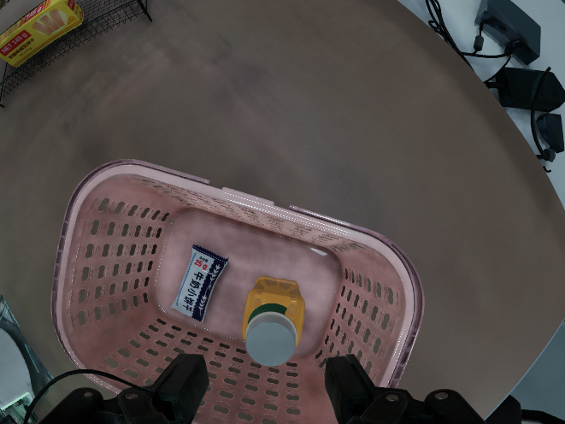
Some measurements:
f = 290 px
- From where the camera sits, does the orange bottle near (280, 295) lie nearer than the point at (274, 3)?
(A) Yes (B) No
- A
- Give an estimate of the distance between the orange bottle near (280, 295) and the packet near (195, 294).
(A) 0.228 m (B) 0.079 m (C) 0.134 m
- C
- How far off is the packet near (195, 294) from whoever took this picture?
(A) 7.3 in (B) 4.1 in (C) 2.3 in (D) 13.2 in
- D
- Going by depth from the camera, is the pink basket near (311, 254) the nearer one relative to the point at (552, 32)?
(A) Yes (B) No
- A
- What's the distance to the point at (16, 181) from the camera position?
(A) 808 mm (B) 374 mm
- B
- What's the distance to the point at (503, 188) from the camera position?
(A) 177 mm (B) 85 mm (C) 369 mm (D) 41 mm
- C
